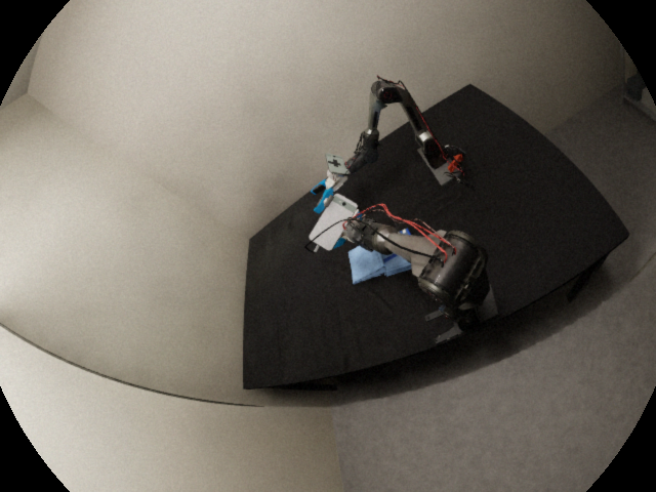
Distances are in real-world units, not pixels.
How far is it from pixel (205, 414) over to pixel (324, 93)? Reply in plain English.
Pixel (324, 93) lies at a distance from pixel (205, 414) of about 1634 mm.
How far is it from pixel (405, 159) over to pixel (543, 129)? Reply in plain English.
Pixel (543, 129) lies at a distance from pixel (405, 159) of about 1360 mm.
How far is it from pixel (278, 210) over to pixel (449, 373)? Reply in plain English.
Pixel (449, 373) lies at a distance from pixel (278, 210) of about 1467 mm.
Checking: how far is pixel (543, 129) from my camera right now? Reply in plain English.
Seen from the camera, pixel (543, 129) lies at a depth of 1204 mm.
